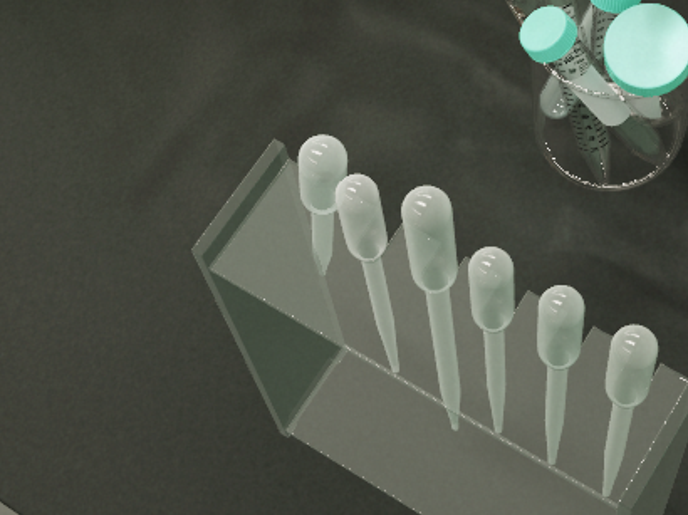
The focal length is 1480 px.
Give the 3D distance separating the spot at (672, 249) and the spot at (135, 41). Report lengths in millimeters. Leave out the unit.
271
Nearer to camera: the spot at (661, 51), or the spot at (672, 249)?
spot at (661, 51)
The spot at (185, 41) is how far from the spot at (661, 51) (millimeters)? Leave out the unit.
252
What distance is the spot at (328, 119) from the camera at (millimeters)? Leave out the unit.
680
